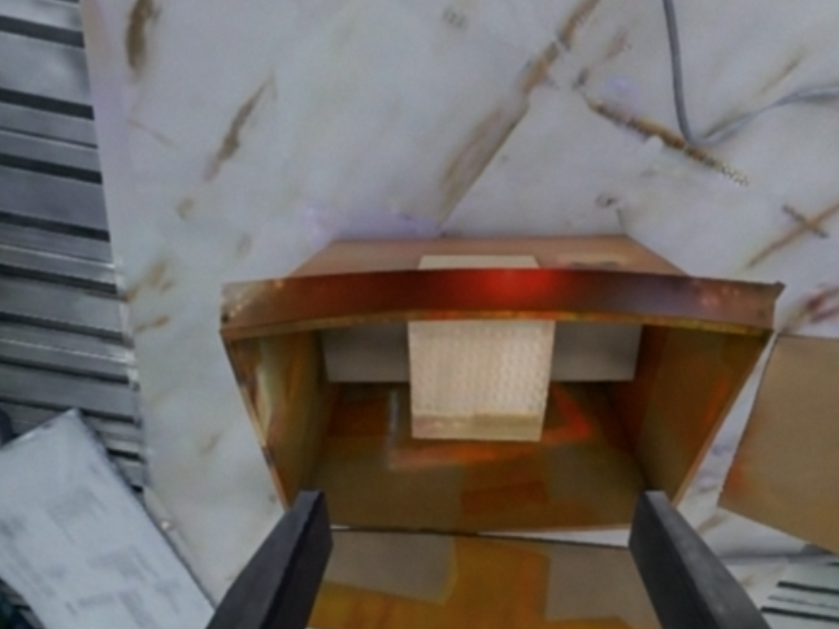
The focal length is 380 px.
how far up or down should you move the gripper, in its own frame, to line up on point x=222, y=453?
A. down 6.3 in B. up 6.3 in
A
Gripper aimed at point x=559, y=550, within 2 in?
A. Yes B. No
B
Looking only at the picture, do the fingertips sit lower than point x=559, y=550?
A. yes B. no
B
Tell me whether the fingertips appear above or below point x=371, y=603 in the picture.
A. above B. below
A
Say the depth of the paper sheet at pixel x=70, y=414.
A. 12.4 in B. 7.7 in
A
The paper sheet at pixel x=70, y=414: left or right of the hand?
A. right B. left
B
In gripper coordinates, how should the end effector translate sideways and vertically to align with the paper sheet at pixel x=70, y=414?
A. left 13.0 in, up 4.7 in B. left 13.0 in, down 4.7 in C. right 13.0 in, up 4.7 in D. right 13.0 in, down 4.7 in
B
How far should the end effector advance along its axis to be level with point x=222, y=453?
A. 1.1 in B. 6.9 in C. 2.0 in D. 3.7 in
B
